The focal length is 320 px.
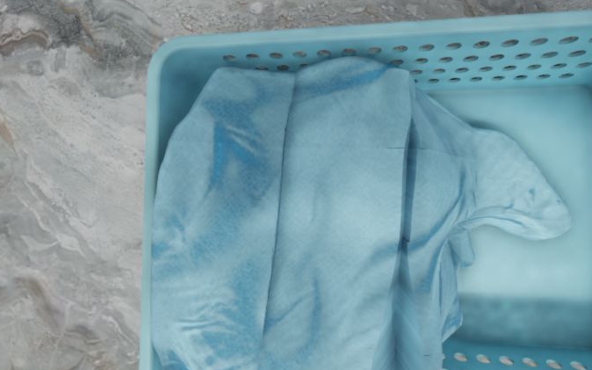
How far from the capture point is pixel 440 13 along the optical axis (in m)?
0.225

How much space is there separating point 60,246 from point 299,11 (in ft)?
0.958

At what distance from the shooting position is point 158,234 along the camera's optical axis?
0.177m

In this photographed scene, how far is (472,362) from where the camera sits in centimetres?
20.7

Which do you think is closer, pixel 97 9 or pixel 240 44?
pixel 240 44

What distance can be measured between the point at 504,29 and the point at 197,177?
172 millimetres

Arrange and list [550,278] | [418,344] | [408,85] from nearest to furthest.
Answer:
[418,344] < [408,85] < [550,278]

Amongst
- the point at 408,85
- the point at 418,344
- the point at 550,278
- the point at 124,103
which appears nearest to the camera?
the point at 418,344

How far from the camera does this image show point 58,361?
0.308 meters

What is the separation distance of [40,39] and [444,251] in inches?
15.18

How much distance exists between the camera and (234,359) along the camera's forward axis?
0.169 m

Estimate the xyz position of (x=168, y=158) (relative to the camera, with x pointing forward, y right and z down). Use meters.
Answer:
(0.174, -0.067, -0.016)

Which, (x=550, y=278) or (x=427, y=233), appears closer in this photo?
(x=427, y=233)

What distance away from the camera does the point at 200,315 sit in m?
0.172

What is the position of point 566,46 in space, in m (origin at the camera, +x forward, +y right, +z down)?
(0.152, 0.144, -0.074)

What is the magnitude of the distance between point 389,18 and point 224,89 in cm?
14.7

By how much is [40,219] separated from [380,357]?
31.1 cm

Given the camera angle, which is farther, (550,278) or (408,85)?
(550,278)

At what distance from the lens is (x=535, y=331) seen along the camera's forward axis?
221mm

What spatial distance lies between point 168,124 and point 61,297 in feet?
0.720

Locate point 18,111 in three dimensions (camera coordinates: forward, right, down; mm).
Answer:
(307, -255, -71)

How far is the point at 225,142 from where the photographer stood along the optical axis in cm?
17.3

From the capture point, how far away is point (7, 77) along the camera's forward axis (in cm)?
30.8
